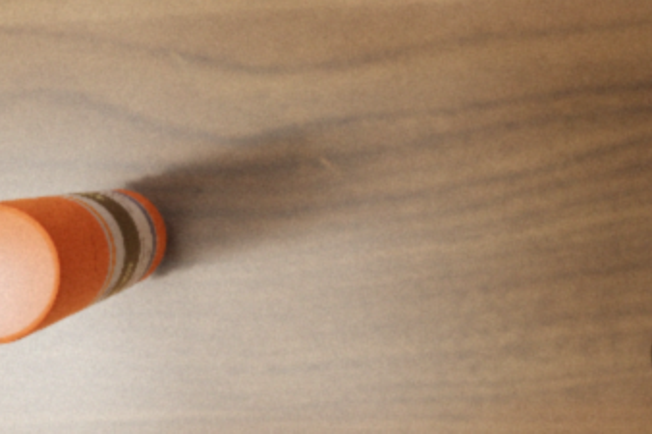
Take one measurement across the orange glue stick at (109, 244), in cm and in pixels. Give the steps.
Real span ≈ 2.4 cm
Edges: (94, 191), (123, 290)
Span in the image = √((123 - 94)² + (290 - 191)²) = 103 px
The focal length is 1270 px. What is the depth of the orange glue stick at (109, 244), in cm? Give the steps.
Depth = focal length · real span / span in the image = 1270 · 2.4 / 103 = 29.6 cm
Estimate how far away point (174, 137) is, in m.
0.336
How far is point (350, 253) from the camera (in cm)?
33.2
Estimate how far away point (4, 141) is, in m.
0.338
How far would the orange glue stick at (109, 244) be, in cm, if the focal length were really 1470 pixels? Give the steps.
Depth = focal length · real span / span in the image = 1470 · 2.4 / 103 = 34.3 cm
